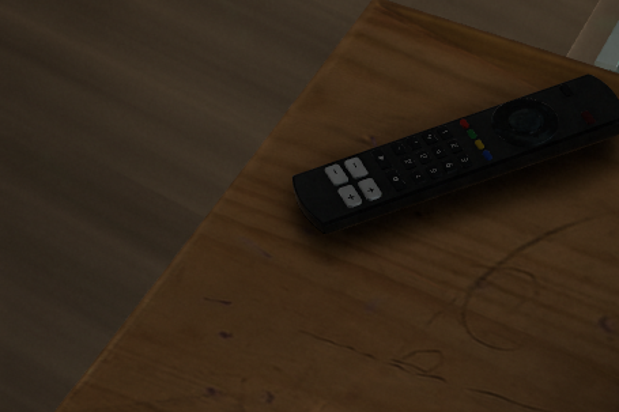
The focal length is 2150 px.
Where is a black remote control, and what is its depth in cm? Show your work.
Pixel: (327, 201)
Edge pixels: (299, 207), (618, 99)
Apparent span = sqrt((618 - 299)**2 + (207 - 99)**2) = 337 px
Actual span ~ 16.4 cm
Depth = focal length * actual span / apparent span = 2150 * 16.4 / 337 = 104.6 cm
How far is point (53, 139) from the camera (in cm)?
238.9
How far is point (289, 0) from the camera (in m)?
2.570
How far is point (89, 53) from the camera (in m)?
2.497
